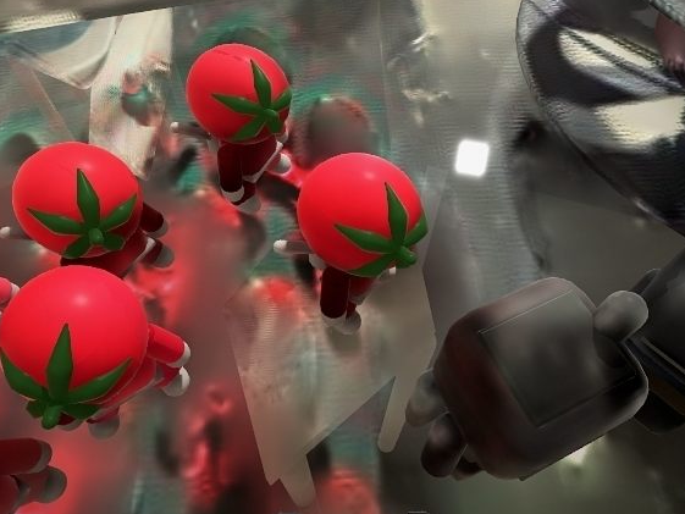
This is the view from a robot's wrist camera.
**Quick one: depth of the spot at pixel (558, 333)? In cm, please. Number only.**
8.3

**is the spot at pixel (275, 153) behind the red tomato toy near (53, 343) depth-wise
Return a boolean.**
True

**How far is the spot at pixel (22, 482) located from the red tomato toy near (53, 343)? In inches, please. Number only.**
1.6

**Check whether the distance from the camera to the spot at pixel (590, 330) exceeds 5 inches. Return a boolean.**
False

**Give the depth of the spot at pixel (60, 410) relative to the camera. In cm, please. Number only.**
9.0

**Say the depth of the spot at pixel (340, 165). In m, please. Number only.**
0.105

